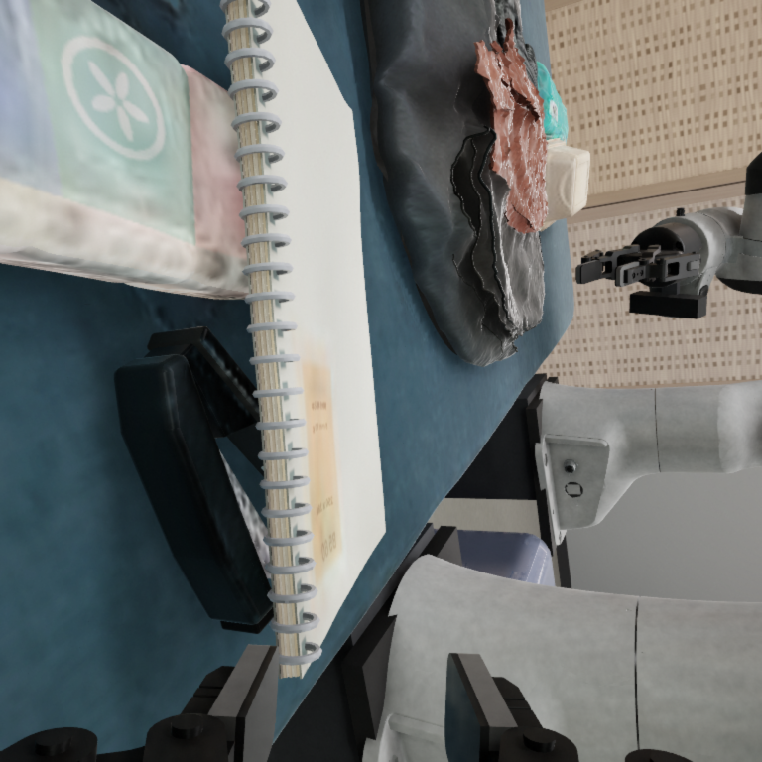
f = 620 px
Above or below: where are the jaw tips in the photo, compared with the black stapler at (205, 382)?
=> In the photo, the jaw tips are below the black stapler at (205, 382).
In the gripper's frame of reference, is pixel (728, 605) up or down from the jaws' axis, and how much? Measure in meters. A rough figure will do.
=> The up/down move of the end effector in its own frame that lines it up with pixel (728, 605) is 0.04 meters down.
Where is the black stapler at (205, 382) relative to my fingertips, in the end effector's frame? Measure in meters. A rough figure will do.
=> Shift 0.06 meters left, 0.08 meters up and 0.08 meters forward.
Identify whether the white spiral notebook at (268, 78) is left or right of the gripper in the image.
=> Going by the photo, left.
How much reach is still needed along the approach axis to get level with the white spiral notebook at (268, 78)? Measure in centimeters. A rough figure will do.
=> I'd say 6 centimeters.
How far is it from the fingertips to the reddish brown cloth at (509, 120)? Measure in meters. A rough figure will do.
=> 0.44 meters away.
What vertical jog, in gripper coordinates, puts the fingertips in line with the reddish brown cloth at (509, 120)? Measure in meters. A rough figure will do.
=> The TCP, moving up or down in the end effector's frame to center on the reddish brown cloth at (509, 120), needs to go 0.29 meters up.
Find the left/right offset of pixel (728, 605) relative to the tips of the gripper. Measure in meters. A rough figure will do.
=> Just about 0.20 meters right.
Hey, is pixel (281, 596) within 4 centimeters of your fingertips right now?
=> no
